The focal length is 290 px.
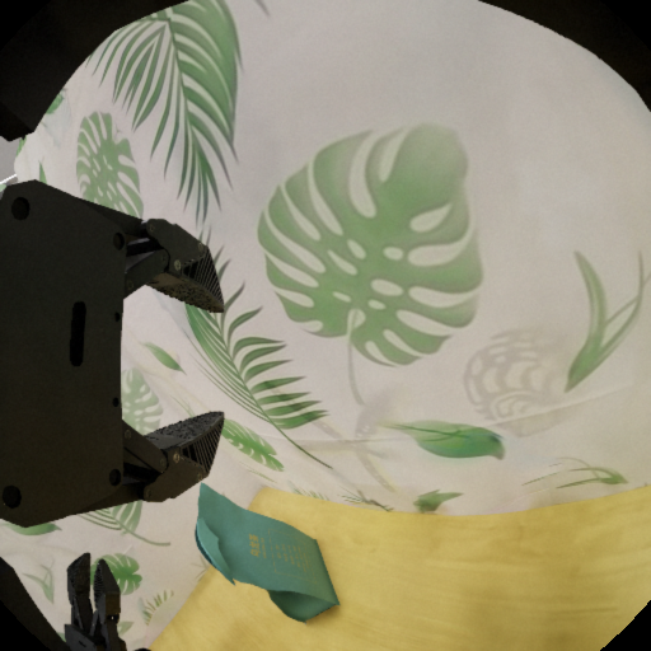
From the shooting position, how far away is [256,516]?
374mm

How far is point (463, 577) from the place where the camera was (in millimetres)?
234

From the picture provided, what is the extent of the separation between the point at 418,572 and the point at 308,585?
14.8 centimetres

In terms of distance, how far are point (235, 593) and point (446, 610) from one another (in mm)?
402

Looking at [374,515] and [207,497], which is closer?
[207,497]

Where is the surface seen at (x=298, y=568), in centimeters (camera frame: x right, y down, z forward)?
(-3.8, 33.8, 30.8)

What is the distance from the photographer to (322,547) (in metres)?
0.401

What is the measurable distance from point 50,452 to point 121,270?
5.4 cm

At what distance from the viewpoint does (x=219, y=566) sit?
9.43 inches

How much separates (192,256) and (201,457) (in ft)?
0.349

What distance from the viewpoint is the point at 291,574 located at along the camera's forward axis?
0.953 ft

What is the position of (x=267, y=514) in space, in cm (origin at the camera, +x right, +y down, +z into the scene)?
(-12.9, 42.0, 55.1)

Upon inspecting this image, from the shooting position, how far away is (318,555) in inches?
15.03

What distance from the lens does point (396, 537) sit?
13.67 inches

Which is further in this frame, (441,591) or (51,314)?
(441,591)

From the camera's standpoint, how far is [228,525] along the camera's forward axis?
1.051 feet
